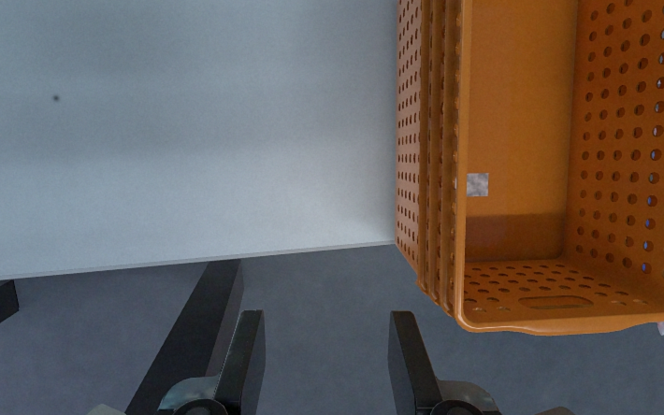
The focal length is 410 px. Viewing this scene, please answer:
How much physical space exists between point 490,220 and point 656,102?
0.141 metres

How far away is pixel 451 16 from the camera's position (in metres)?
0.251

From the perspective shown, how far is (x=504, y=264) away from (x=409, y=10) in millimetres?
232

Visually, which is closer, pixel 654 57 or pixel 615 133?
pixel 654 57

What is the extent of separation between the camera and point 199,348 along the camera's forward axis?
2.697 ft

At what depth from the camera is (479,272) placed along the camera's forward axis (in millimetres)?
341

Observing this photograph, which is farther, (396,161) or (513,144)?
(396,161)

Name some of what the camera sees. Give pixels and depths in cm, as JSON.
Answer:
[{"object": "orange basket", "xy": [405, 127], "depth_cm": 36.8}]

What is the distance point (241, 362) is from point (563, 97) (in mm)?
368

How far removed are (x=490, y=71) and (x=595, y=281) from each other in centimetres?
18.8

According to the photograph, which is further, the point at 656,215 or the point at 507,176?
the point at 507,176

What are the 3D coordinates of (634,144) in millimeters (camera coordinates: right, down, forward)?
(221, -46, 306)

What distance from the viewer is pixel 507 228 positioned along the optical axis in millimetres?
369

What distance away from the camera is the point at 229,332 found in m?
1.040

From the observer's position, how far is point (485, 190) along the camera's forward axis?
362 mm

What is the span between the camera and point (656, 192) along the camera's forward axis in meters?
0.291

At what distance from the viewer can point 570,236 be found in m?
0.367

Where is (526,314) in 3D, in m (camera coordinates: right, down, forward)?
(0.124, 0.069, 0.265)
